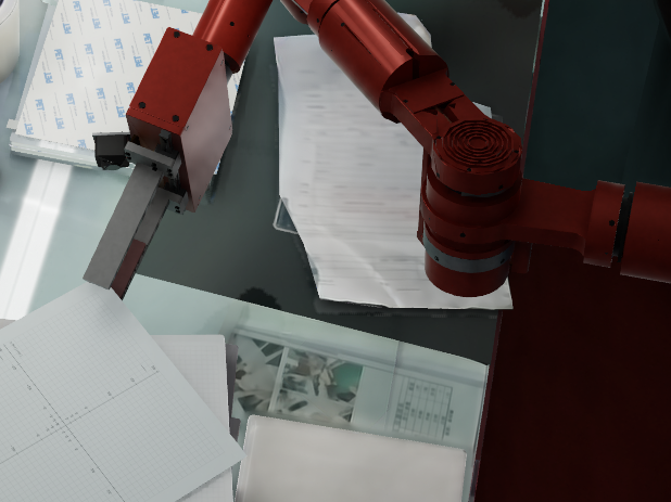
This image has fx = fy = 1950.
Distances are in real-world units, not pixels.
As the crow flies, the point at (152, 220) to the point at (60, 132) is 1.0 ft.
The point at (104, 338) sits 4.5 ft from the camera.
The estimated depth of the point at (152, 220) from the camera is 4.7 ft.
